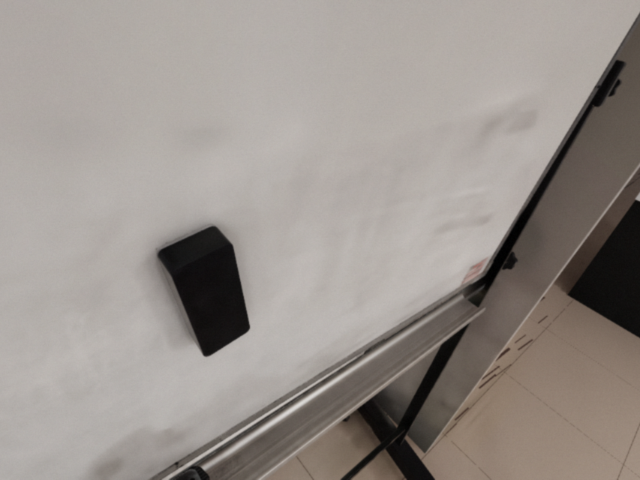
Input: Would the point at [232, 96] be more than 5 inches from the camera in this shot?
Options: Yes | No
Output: Yes
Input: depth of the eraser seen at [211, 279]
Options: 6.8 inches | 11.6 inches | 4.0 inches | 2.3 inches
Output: 11.6 inches
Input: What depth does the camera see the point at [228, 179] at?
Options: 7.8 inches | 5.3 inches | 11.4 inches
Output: 11.4 inches
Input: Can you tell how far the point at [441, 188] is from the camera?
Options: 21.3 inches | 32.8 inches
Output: 21.3 inches
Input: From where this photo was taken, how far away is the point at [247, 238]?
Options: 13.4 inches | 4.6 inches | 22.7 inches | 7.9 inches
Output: 13.4 inches
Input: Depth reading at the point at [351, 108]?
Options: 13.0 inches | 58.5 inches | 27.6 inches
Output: 13.0 inches
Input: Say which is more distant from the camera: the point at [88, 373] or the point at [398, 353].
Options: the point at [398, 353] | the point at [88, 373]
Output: the point at [398, 353]
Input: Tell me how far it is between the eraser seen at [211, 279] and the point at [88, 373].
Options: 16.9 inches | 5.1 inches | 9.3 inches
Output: 5.1 inches
